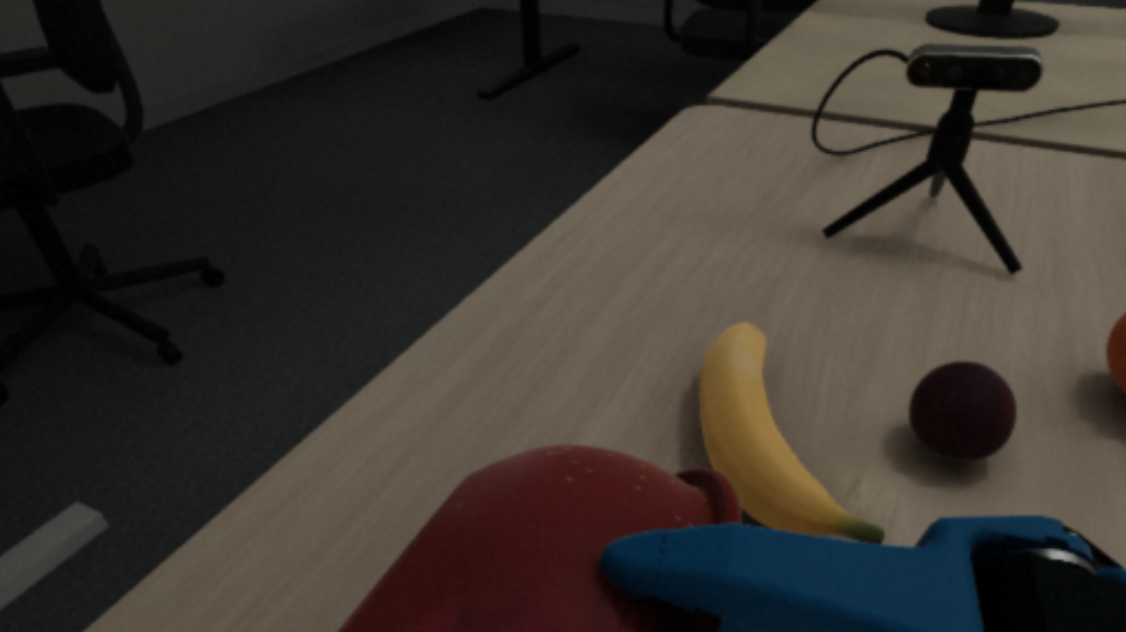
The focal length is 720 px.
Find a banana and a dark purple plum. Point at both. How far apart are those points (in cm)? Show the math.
Banana: at (771, 497), depth ≈ 34.8 cm
Dark purple plum: at (958, 409), depth ≈ 37.5 cm
Gap in the image plane ≈ 11.3 cm
Depth gap = 37.5 − 34.8 = 2.7 cm
Total distance = √(gap in the image plane² + depth gap²) = √(11.3² + 2.7²) = 11.6 cm
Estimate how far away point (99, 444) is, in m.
1.51
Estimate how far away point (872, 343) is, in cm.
49.1
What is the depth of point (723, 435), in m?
0.38
